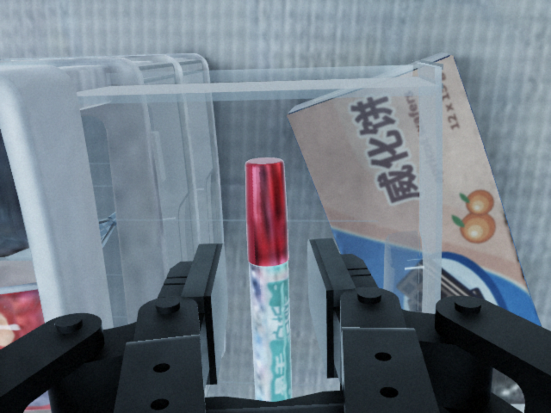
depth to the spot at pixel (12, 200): 166mm.
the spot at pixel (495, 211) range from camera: 312mm.
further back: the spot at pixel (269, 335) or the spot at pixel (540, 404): The spot at pixel (269, 335).
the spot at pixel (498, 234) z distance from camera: 315mm.
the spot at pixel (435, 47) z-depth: 333mm.
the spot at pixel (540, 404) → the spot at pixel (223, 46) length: 298mm.
